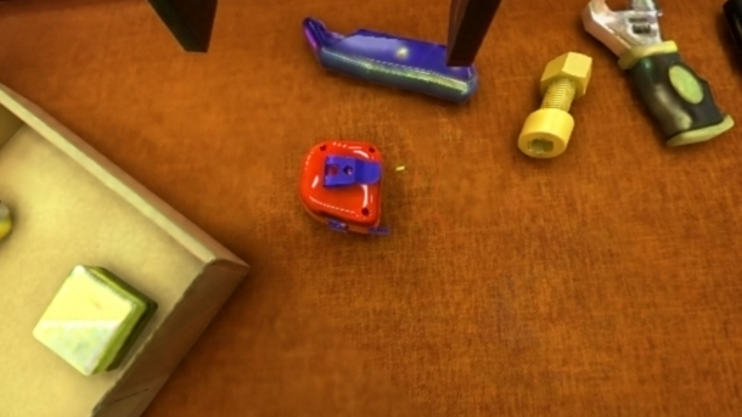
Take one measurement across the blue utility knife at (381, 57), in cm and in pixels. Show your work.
Real size ≈ 13.1 cm
Edges: (306, 39), (477, 80)
Size in the image = √((477 - 306)² + (80 - 39)²) = 176 px
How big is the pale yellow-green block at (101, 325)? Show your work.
Real size ≈ 5.7 cm
Edges: (56, 295), (132, 346)
Size in the image = √((132 - 56)² + (346 - 295)²) = 92 px
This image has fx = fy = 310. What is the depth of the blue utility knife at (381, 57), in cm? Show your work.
Distance = focal length × real size / size in the image = 310 × 13.1 / 176 = 23.1 cm
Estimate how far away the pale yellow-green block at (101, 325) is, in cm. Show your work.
Distance = focal length × real size / size in the image = 310 × 5.7 / 92 = 19.2 cm
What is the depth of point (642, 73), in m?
0.214
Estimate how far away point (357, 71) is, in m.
0.234
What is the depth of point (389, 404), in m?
0.195
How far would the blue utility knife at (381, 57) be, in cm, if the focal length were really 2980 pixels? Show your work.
Distance = focal length × real size / size in the image = 2980 × 13.1 / 176 = 221.8 cm
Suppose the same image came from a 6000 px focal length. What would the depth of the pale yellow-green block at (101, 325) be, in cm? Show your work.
Distance = focal length × real size / size in the image = 6000 × 5.7 / 92 = 371.7 cm
